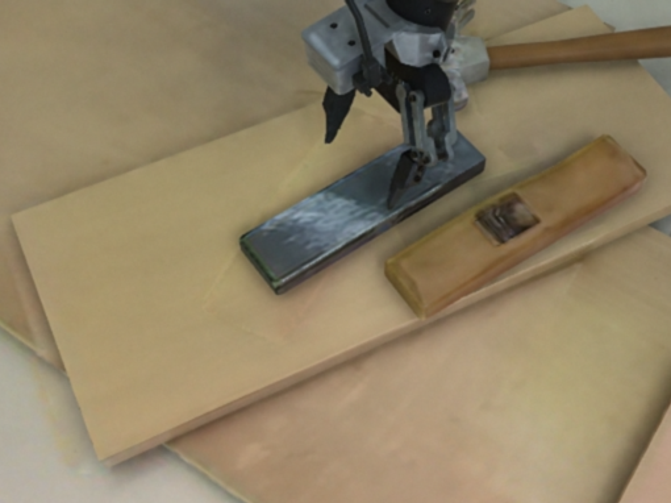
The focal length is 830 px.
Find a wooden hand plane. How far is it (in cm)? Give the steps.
Location: (503, 223)
Edge pixels: (498, 193), (534, 254)
Apparent size = √((534 - 498)² + (254 - 193)²) = 71 px
Physical size ≈ 5.9 cm
Distance from the camera = focal length × physical size / apparent size = 830 × 5.9 / 71 = 69.0 cm
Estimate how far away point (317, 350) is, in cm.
65.4
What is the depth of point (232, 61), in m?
0.830
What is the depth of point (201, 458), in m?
0.629
